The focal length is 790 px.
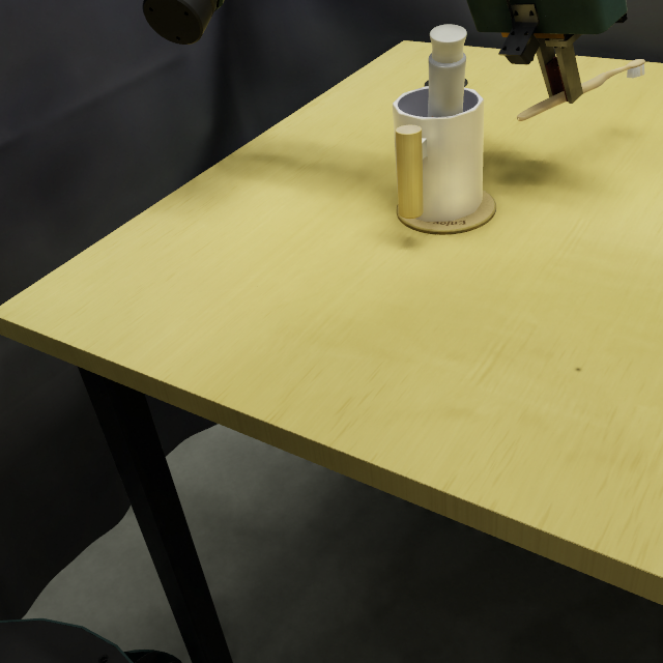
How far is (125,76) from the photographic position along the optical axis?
133.6cm

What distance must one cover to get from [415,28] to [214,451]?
896 millimetres

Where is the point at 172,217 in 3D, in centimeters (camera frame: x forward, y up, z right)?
(84.1, 12.2, -17.0)

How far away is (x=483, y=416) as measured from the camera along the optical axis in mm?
552

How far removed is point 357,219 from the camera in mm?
796

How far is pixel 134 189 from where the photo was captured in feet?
4.390

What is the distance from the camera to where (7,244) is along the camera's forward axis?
3.913 ft

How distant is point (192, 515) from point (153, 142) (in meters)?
0.688

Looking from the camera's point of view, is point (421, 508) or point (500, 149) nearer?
point (500, 149)

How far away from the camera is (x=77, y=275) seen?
765 millimetres

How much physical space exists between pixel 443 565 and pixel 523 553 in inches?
5.42

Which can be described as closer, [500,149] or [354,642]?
[500,149]

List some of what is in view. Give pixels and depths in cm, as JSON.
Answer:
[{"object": "white mug", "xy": [431, 171], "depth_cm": 73.3}, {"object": "white toothpaste tube", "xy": [445, 94], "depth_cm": 68.7}, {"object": "wooden toothbrush", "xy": [633, 70], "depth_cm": 83.0}, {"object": "round coaster", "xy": [467, 224], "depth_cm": 75.6}]

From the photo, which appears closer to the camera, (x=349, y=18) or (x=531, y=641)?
(x=531, y=641)

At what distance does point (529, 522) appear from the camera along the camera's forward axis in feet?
1.561

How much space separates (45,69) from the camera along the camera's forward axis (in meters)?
1.251

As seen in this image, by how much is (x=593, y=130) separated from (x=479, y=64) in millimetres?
272

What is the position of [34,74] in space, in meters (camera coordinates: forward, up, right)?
(1.241, 0.406, -0.468)
